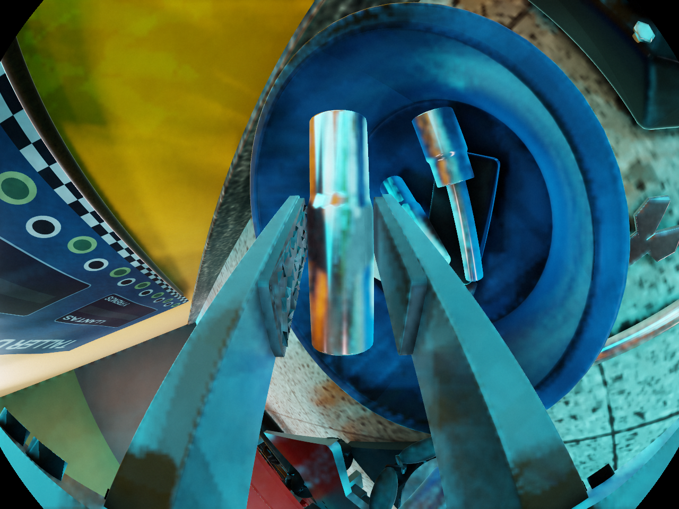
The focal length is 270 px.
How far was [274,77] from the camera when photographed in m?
0.176

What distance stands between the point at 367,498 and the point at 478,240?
0.432 metres

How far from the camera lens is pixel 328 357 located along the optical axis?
20.5 centimetres

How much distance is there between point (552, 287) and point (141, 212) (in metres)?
0.389

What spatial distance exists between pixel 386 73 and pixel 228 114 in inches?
5.71

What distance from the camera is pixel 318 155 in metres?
0.083

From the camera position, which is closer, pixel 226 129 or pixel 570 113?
pixel 570 113

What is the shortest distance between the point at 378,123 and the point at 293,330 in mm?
186

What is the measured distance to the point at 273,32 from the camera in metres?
0.138

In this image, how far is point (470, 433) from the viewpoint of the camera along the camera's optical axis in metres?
0.024

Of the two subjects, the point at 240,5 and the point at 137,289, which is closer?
the point at 240,5

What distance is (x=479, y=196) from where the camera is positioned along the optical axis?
0.473ft

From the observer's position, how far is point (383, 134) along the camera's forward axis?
0.199 m

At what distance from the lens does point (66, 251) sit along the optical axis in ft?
0.680

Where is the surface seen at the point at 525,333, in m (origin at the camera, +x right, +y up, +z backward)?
(0.103, -0.044, -0.120)

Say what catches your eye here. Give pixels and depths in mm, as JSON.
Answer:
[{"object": "socket", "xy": [438, 124], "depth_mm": 125}, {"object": "big spanner", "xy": [643, 243], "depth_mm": 81}, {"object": "metal cylinder", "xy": [336, 227], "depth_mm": 82}]

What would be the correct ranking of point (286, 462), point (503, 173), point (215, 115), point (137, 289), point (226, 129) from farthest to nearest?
point (286, 462) → point (137, 289) → point (226, 129) → point (215, 115) → point (503, 173)

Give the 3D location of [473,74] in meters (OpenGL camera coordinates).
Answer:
(0.059, 0.079, -0.089)
